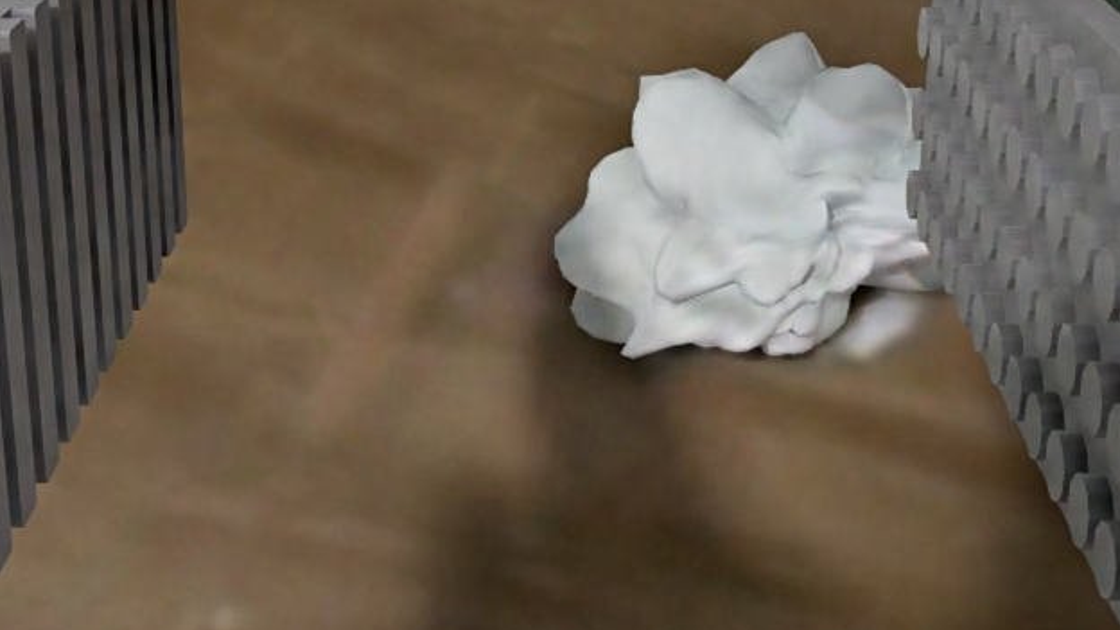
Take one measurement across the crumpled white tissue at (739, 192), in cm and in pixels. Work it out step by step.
Real size ≈ 3.1 cm
Endpoints: (726, 80), (758, 345)
Size in pixels = √((758 − 726)² + (345 − 80)²) = 267 px
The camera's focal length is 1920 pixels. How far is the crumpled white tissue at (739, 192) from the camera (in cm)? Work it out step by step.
Distance = focal length × real size ÷ size in pixels = 1920 × 3.1 ÷ 267 = 22.3 cm
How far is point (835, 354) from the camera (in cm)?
23.7
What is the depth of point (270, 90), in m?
0.250
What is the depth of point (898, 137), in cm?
22.2
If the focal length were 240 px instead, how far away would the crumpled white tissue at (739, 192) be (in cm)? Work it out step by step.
Distance = focal length × real size ÷ size in pixels = 240 × 3.1 ÷ 267 = 2.8 cm
